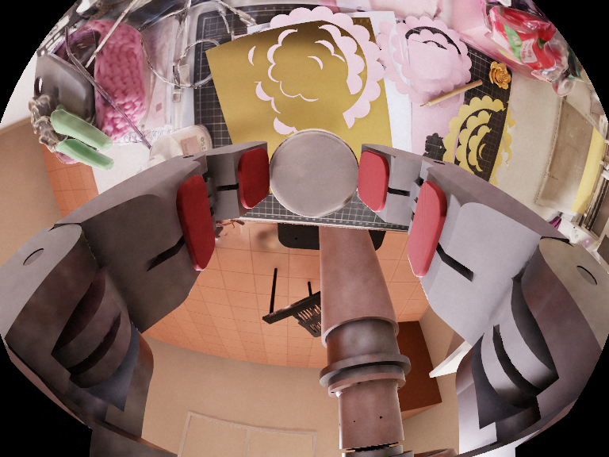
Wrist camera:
how far is the yellow spiral paper flower @ 476,104 from the pink paper sheet @ 420,120 in real life 0.101 metres
the depth at point 415,177? 0.094 metres
Judge whether the pink paper sheet @ 420,120 lies more than 0.2 metres away from the camera. Write 1 for yes and 0 for no. 1
What's the camera depth reading for the pink spiral paper flower @ 377,68? 0.205 metres
